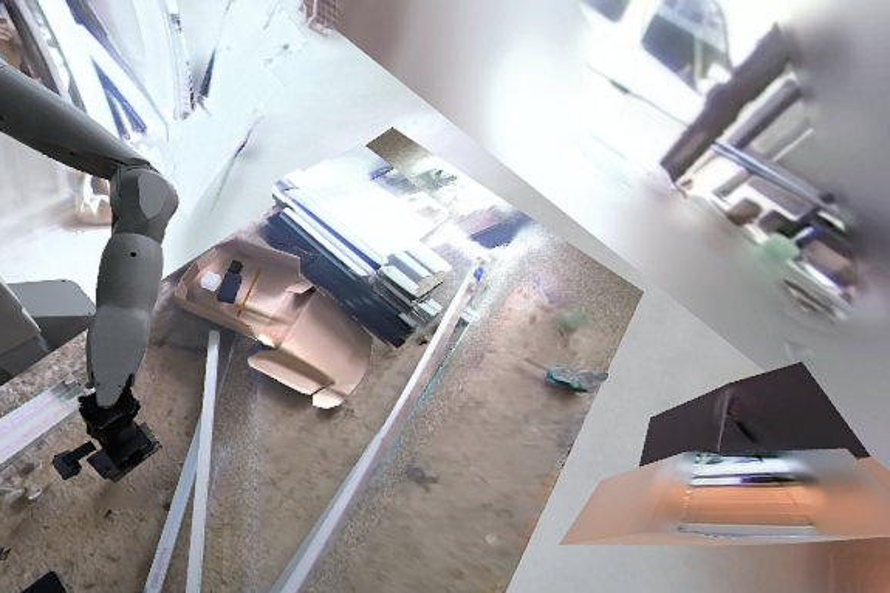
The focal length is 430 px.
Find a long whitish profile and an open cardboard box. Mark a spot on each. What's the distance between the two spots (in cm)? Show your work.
Long whitish profile: at (355, 485), depth ≈ 100.7 cm
Open cardboard box: at (282, 322), depth ≈ 125.1 cm
Offset in the image plane ≈ 43.9 cm
Depth offset = 125.1 − 100.7 = 24.4 cm
Total distance = √(offset in the image plane² + depth offset²) = √(43.9² + 24.4²) = 50.2 cm
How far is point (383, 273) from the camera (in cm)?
131.6
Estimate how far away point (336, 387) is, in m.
1.18
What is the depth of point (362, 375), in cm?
121.6
